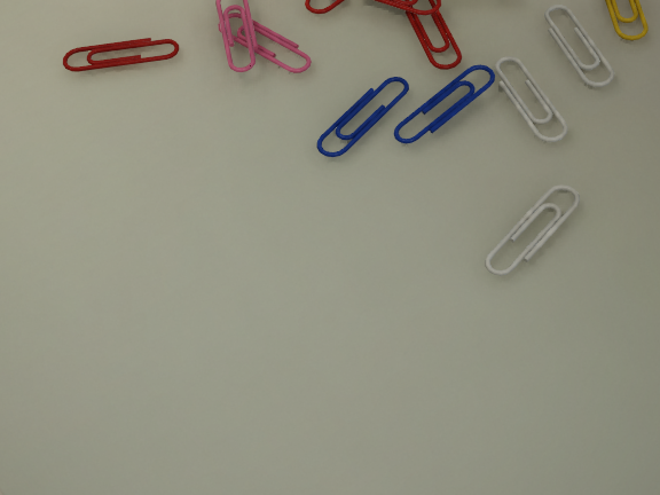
the blue paper clip at 355,105 distance from lens (inches): 13
the white paper clip at 531,218 depth (inches): 12
the pink paper clip at 227,30 distance from lens (inches): 14
camera-to-spot at 453,42 distance (inches): 13
the spot at 251,23 depth value (inches): 14
the spot at 576,62 camera depth (inches): 13
estimated depth of the spot at 283,41 (inches): 14
the spot at 339,124 distance to camera (inches): 13
